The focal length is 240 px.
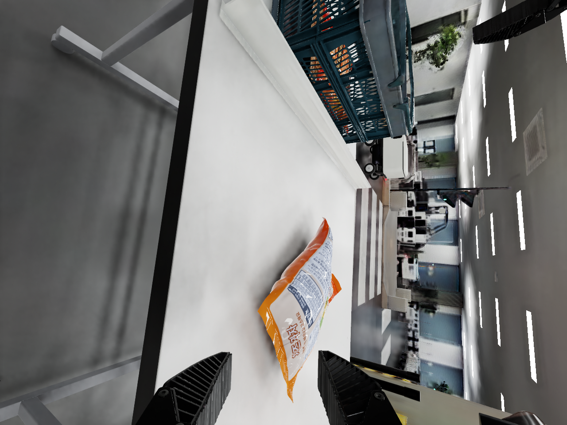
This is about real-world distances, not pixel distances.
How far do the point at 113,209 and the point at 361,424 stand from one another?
38.16 inches

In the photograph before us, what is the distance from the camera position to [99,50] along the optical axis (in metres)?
0.741

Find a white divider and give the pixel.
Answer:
(246, 28)

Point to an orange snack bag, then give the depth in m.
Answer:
(299, 321), 0.281 m

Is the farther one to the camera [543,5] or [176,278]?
[543,5]

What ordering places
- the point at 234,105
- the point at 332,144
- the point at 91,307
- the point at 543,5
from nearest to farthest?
the point at 234,105 < the point at 543,5 < the point at 332,144 < the point at 91,307

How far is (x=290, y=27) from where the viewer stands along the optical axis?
32.1 cm

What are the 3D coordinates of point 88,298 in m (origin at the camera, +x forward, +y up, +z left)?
(0.776, -0.277, 0.628)

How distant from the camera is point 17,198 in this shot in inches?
25.29

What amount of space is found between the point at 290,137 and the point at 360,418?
0.350 meters

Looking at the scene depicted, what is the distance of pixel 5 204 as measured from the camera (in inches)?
24.54

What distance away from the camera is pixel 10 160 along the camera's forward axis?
631 mm

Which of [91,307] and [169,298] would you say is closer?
[169,298]

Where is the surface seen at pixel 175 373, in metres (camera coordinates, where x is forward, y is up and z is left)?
(0.203, -0.136, 0.092)

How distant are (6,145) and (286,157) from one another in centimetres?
77.2

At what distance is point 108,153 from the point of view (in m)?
0.829

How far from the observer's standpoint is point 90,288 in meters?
0.780

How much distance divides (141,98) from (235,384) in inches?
40.85

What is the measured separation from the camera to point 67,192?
731mm

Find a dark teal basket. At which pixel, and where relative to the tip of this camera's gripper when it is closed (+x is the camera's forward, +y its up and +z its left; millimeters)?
(386, 53), offset (121, 311, -135)
